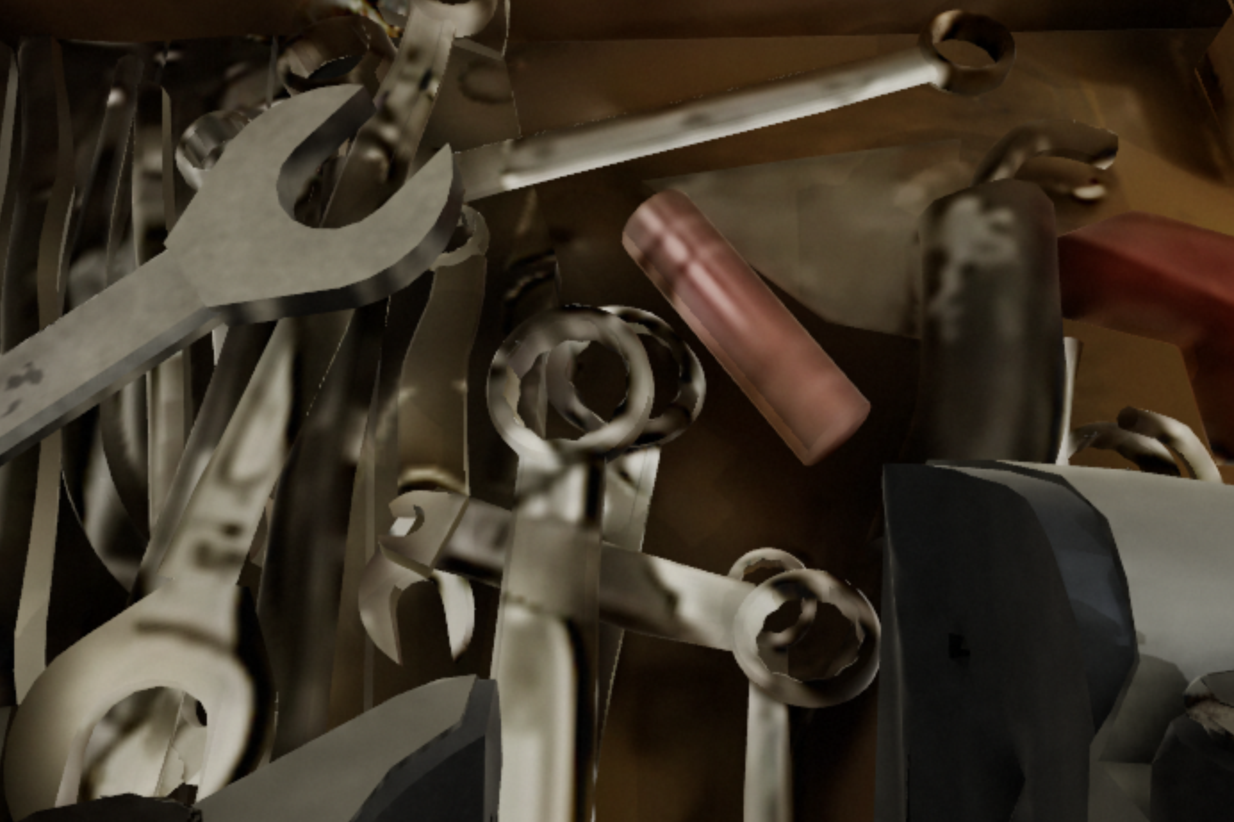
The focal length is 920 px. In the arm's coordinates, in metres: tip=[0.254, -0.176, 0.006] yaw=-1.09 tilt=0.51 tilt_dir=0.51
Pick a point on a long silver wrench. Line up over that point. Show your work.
Long silver wrench: pixel (557, 728)
Spot straight below the gripper: (678, 818)
Gap right in the picture: about -0.020 m
Gap up in the picture: about 0.012 m
Picture right, in the arm's axes = (cos(yaw), sin(yaw)) = (cos(-1.09), sin(-1.09)) = (0.462, -0.887)
Picture up, in the arm's axes = (-sin(yaw), cos(yaw)) = (0.887, 0.462)
Move = gap right * picture right + gap up * picture up = -0.020 * (0.462, -0.887) + 0.012 * (0.887, 0.462) = (0.001, 0.023) m
Goal = tip + move = (0.254, -0.176) + (0.001, 0.023) = (0.255, -0.153) m
Distance to move = sqrt(0.001^2 + 0.023^2) = 0.023 m
Lined up to begin with (within 0.02 m)? 0.023 >= 0.02, so no
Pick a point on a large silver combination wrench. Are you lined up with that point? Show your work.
Large silver combination wrench: pixel (254, 279)
Spot straight below the gripper: (678, 818)
Gap right in the picture: about -0.078 m
Gap up in the picture: about 0.088 m
Picture right, in the arm's axes = (cos(yaw), sin(yaw)) = (cos(-1.09), sin(-1.09)) = (0.462, -0.887)
Picture up, in the arm's axes = (-sin(yaw), cos(yaw)) = (0.887, 0.462)
Move = gap right * picture right + gap up * picture up = -0.078 * (0.462, -0.887) + 0.088 * (0.887, 0.462) = (0.042, 0.110) m
Goal = tip + move = (0.254, -0.176) + (0.042, 0.110) = (0.296, -0.066) m
Distance to move = sqrt(0.042^2 + 0.110^2) = 0.118 m
Lined up (within 0.02 m)? 0.118 >= 0.02, so no
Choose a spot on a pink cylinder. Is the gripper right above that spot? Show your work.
Pink cylinder: pixel (724, 312)
Spot straight below the gripper: (678, 818)
Gap right in the picture: about 0.010 m
Gap up in the picture: about 0.094 m
Picture right, in the arm's axes = (cos(yaw), sin(yaw)) = (cos(-1.09), sin(-1.09)) = (0.462, -0.887)
Picture up, in the arm's axes = (-sin(yaw), cos(yaw)) = (0.887, 0.462)
Move = gap right * picture right + gap up * picture up = 0.010 * (0.462, -0.887) + 0.094 * (0.887, 0.462) = (0.088, 0.035) m
Goal = tip + move = (0.254, -0.176) + (0.088, 0.035) = (0.342, -0.141) m
Distance to move = sqrt(0.088^2 + 0.035^2) = 0.095 m
Lined up (within 0.02 m)? 0.095 >= 0.02, so no
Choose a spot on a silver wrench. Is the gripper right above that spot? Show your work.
Silver wrench: pixel (535, 164)
Spot straight below the gripper: (678, 818)
Gap right in the picture: about -0.034 m
Gap up in the picture: about 0.141 m
Picture right, in the arm's axes = (cos(yaw), sin(yaw)) = (cos(-1.09), sin(-1.09)) = (0.462, -0.887)
Picture up, in the arm's axes = (-sin(yaw), cos(yaw)) = (0.887, 0.462)
Move = gap right * picture right + gap up * picture up = -0.034 * (0.462, -0.887) + 0.141 * (0.887, 0.462) = (0.109, 0.095) m
Goal = tip + move = (0.254, -0.176) + (0.109, 0.095) = (0.363, -0.081) m
Distance to move = sqrt(0.109^2 + 0.095^2) = 0.145 m
Lined up (within 0.02 m)? 0.145 >= 0.02, so no
